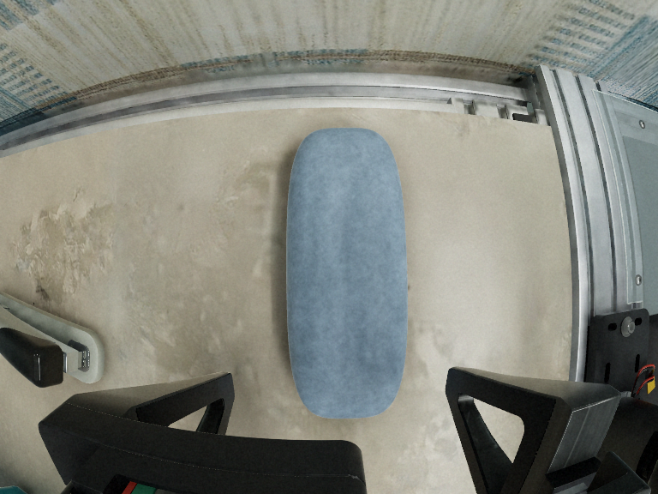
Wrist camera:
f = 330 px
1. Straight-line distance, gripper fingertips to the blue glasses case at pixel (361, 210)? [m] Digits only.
0.083
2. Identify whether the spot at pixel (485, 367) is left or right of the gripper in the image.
right
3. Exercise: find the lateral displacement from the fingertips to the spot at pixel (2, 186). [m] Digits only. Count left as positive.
0.333
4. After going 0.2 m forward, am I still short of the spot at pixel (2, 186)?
nope
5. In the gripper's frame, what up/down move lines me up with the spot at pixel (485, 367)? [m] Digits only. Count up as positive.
-0.029
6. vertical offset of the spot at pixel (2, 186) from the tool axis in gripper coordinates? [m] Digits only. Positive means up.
0.106
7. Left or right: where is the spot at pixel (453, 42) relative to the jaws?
right
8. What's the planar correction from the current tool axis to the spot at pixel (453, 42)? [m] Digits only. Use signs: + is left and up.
(-0.092, 0.204)
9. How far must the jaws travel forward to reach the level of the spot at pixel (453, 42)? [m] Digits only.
0.109
